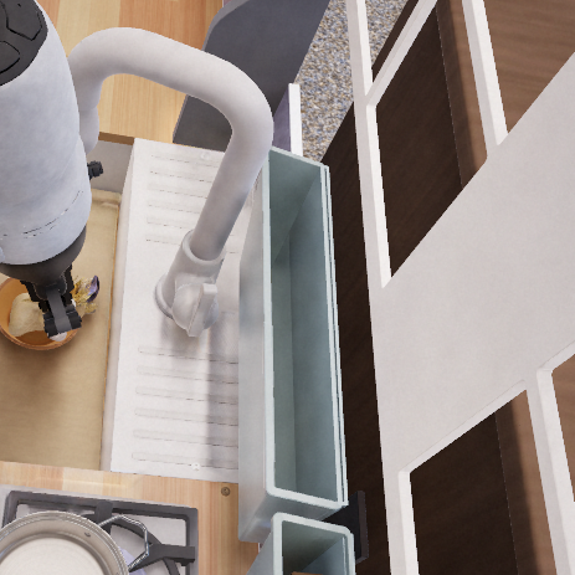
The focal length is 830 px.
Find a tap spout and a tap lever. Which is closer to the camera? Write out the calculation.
Tap spout: pixel (87, 55), depth ≈ 49.0 cm
Tap lever: pixel (190, 317), depth ≈ 63.2 cm
Comparison: 49.0 < 63.2
Closer to the camera: tap spout
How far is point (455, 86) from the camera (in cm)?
67.7
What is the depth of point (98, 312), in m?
0.79
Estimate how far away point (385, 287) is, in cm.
44.6
